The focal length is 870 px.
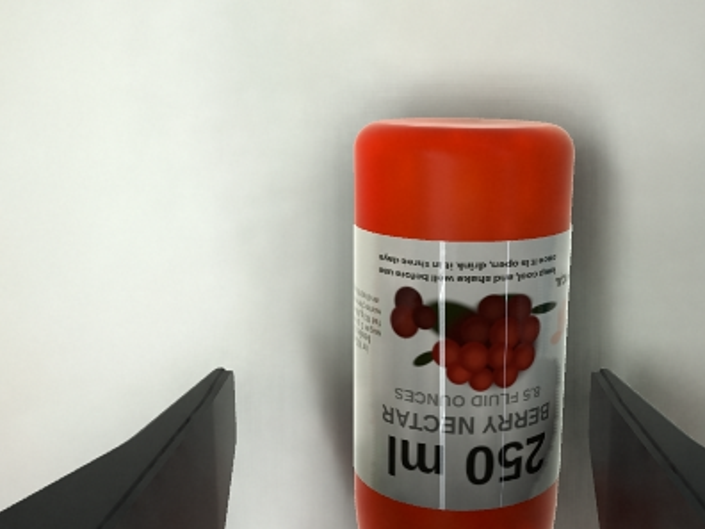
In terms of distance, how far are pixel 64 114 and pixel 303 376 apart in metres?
0.062

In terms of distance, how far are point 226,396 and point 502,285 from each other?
0.044 meters

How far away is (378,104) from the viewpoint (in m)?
0.145

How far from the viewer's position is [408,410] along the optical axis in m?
0.121

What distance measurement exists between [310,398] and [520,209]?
0.204ft

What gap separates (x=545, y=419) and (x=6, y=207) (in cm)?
10.4

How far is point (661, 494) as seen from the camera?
0.318 ft

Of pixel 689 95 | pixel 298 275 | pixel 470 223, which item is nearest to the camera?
pixel 470 223

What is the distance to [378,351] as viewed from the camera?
0.405 ft

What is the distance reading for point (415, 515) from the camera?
0.407 ft

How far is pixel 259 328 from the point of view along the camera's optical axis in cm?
15.8

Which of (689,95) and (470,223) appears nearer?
(470,223)

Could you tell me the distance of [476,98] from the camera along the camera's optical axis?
141 mm

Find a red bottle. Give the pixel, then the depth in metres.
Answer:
(494,243), 0.114 metres

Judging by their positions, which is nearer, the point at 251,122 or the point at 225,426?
the point at 225,426

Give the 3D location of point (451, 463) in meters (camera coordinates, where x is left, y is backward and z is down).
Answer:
(-0.014, -0.121, 0.028)

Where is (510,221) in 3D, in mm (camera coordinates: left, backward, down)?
(-21, -114, -6)

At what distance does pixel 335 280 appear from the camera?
15.3cm
